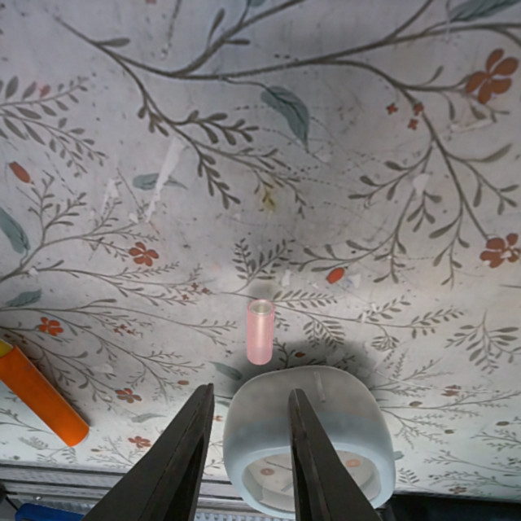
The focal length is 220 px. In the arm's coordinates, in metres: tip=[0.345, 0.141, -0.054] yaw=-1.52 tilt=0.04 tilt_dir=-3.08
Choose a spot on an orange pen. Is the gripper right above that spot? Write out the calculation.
Orange pen: at (28, 390)
Where the gripper would land: (255, 344)
Error right in the image ≈ -0.152 m
Error up in the image ≈ -0.049 m
Image right, in the arm's axes = (cos(yaw), sin(yaw)) = (cos(-1.52), sin(-1.52)) = (0.051, -0.999)
Image up, in the arm's axes = (-sin(yaw), cos(yaw)) = (0.999, 0.051)
Move = error right × image right + error up × image up = -0.152 × (0.051, -0.999) + (-0.049) × (0.999, 0.051) = (-0.057, 0.149) m
Target = tip + move = (0.345, 0.141) + (-0.057, 0.149) = (0.288, 0.290) m
Length of the move = √((-0.057)² + 0.149²) = 0.160 m
Lined up (within 0.02 m)? 0.160 ≥ 0.02, so no
